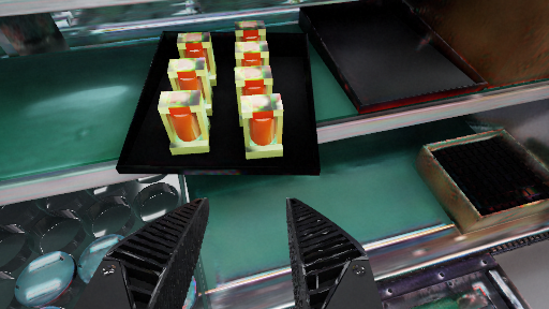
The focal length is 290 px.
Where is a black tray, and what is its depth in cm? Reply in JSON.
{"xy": [388, 64], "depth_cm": 35.3}
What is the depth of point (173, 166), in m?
0.242
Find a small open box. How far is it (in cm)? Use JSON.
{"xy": [463, 221], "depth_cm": 39.9}
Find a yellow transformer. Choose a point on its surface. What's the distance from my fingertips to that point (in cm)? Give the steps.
Where the fingertips would meet: pixel (247, 201), depth ≈ 15.6 cm
Yellow transformer: pixel (186, 117), depth ≈ 22.7 cm
Forward = object depth - fingertip depth = 22.7 - 15.6 = 7.1 cm
Right of the fingertips ≈ -5.6 cm
Down from the fingertips ≈ -5.5 cm
Distance = √(forward² + right² + down²) = √(7.1² + (-5.6)² + (-5.5)²) = 10.6 cm
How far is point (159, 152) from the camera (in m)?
0.258
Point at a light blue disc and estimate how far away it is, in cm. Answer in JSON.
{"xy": [54, 270], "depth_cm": 33.8}
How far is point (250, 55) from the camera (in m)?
0.275
